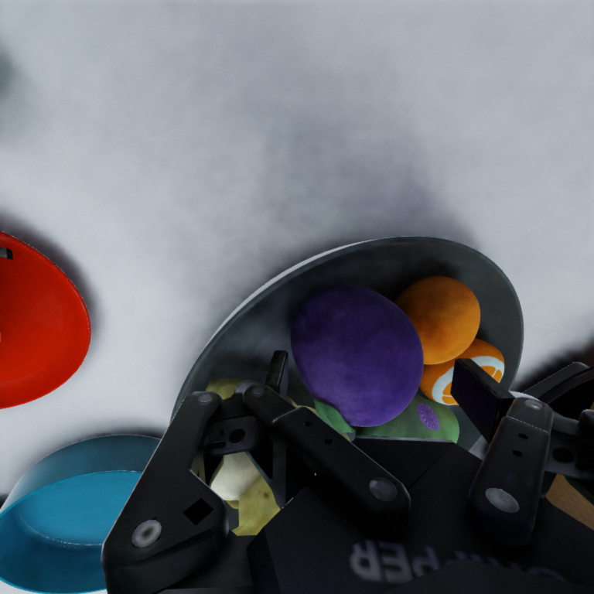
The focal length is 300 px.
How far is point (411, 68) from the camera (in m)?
0.15
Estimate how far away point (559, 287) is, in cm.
26.2
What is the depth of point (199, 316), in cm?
16.9
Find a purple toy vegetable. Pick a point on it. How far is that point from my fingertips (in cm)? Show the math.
Where the fingertips would meet: pixel (364, 360), depth ≈ 16.7 cm
Purple toy vegetable: pixel (345, 379), depth ≈ 14.2 cm
Ahead = object depth - fingertip depth = 14.2 - 16.7 = -2.5 cm
Right of the fingertips ≈ -1.5 cm
Down from the fingertips ≈ 0.4 cm
Straight-line distance = √(ahead² + right² + down²) = √((-2.5)² + (-1.5)² + 0.4²) = 2.9 cm
